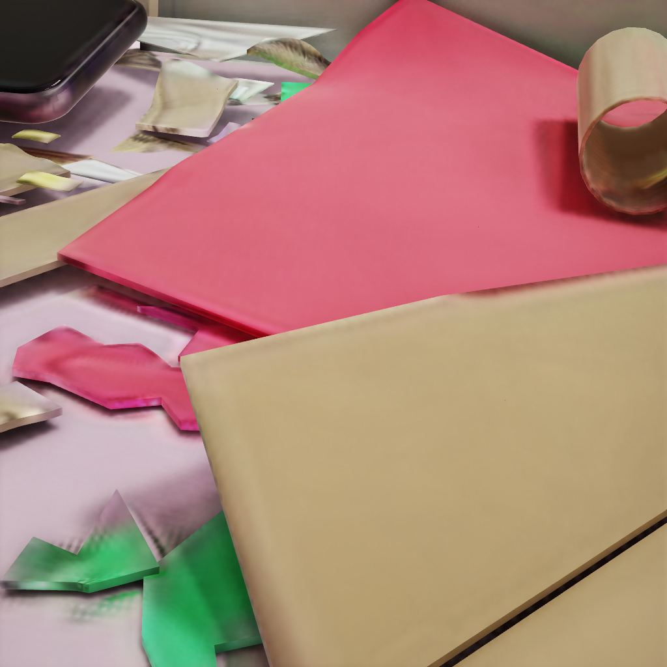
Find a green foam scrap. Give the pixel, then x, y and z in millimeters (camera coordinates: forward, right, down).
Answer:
(122, 553), at (201, -38, 39)

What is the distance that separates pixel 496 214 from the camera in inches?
12.55

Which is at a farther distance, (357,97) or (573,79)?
(573,79)

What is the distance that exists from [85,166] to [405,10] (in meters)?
0.149

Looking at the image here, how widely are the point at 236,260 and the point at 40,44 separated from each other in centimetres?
13.1

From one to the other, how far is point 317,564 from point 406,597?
0.052 feet

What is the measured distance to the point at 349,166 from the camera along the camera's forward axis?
33.4 cm

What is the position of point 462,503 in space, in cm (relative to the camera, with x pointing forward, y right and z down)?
(19.9, 2.3, 3.0)

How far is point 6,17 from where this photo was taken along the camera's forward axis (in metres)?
0.385

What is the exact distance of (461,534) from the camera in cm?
19.6

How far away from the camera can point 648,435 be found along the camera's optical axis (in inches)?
8.86

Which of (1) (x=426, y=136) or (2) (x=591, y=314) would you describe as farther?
(1) (x=426, y=136)

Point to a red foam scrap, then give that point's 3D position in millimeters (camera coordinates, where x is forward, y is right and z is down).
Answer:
(150,385), at (247, -40, 11)

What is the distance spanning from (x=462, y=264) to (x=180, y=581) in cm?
12.8

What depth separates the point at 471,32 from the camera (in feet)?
1.372

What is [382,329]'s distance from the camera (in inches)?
8.72

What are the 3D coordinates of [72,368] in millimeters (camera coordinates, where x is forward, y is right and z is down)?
(251, -58, 8)

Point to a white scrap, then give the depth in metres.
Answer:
(264, 36), 0.421 metres

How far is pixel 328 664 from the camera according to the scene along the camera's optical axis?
0.173 meters

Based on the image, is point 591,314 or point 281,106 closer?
point 591,314
